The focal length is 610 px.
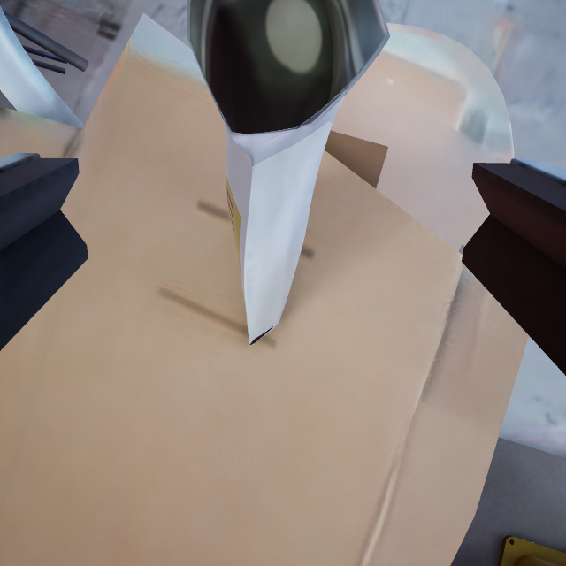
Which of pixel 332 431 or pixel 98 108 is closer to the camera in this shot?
pixel 332 431

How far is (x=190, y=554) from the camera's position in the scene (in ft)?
1.100

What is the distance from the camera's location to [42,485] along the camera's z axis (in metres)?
0.348

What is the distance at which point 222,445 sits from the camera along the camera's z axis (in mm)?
348

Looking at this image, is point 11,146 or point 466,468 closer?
point 466,468

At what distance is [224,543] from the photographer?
33.5cm

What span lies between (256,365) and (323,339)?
42 mm

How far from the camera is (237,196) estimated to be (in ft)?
0.816

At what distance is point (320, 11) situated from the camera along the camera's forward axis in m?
0.212

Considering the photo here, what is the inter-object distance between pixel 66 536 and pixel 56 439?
5.4cm

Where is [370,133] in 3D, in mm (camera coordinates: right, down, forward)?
(78, -133, 538)

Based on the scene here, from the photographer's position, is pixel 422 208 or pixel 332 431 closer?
pixel 332 431

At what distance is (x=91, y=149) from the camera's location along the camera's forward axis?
0.390m

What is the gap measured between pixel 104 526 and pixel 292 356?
0.466 feet

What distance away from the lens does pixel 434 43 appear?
55.9cm

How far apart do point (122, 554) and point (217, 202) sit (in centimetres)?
21.1

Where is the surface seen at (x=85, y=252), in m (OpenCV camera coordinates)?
(-0.039, -0.006, 0.120)
